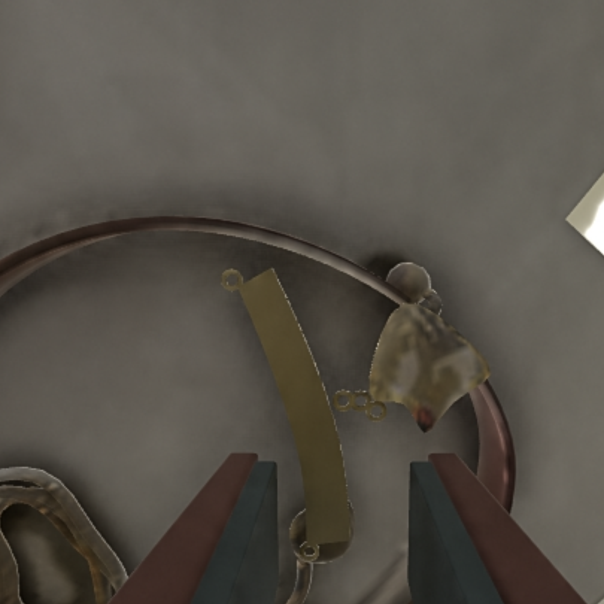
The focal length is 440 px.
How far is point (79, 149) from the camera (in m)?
0.075
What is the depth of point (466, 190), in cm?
8.5
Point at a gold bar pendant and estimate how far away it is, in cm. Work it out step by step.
Location: (276, 327)
Opposite edges: (256, 277), (333, 542)
Size in the image = sqrt((333 - 256)^2 + (542 - 277)^2) = 276 px
True size ≈ 4.1 cm
Distance = focal length * true size / size in the image = 440 * 4.1 / 276 = 6.5 cm
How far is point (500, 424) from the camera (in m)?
0.083
